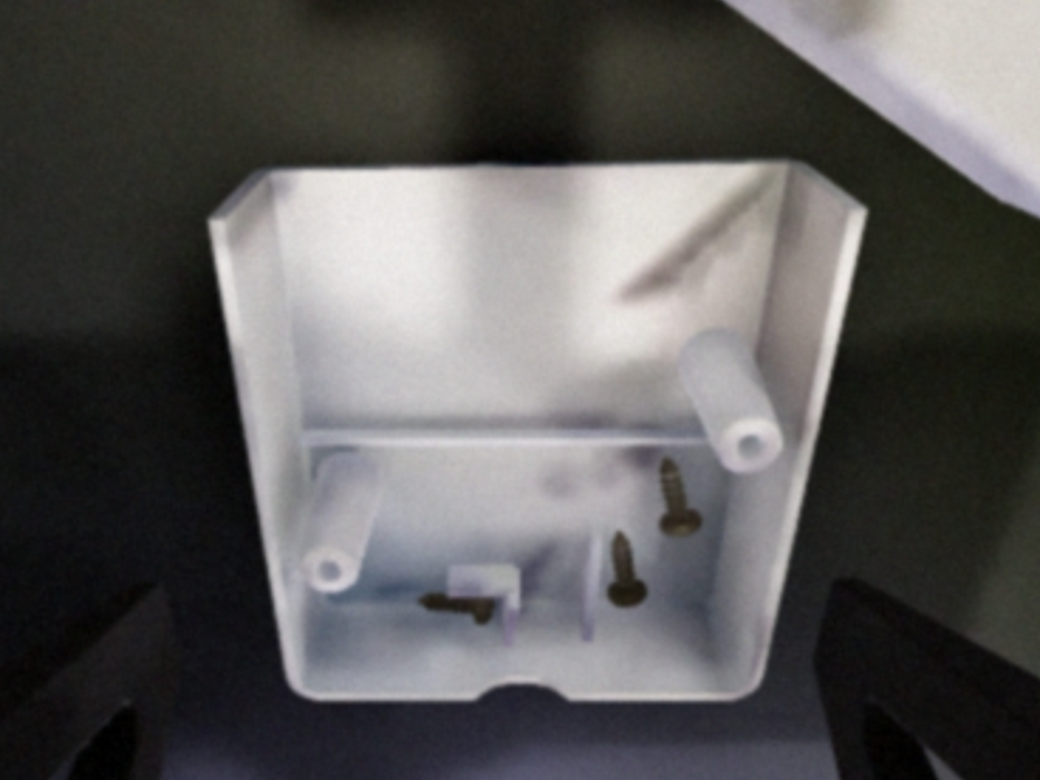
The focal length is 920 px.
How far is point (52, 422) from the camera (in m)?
0.117
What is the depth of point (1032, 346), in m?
0.109
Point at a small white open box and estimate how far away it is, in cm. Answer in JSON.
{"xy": [544, 363], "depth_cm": 10.9}
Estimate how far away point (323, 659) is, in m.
0.122
